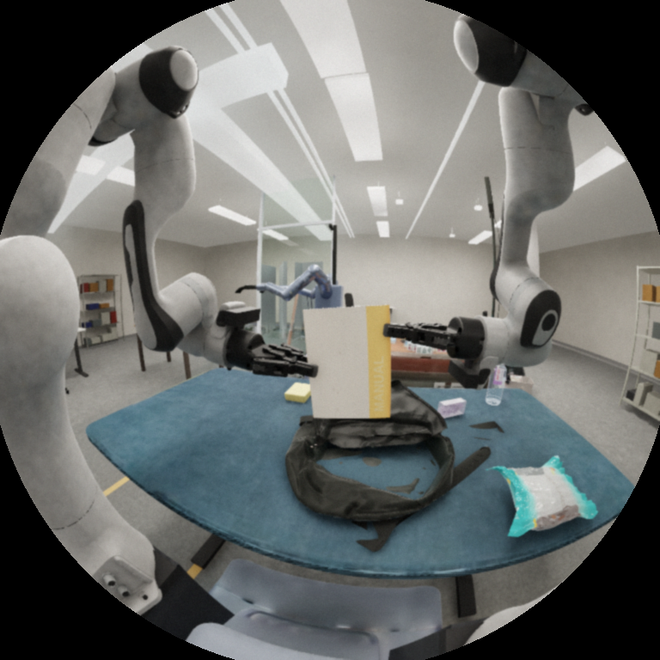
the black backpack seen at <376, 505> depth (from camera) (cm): 30.1
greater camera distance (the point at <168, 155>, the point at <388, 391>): point at <388, 391>
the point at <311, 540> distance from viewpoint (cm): 25.1
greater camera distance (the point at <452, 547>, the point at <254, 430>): point at <254, 430>
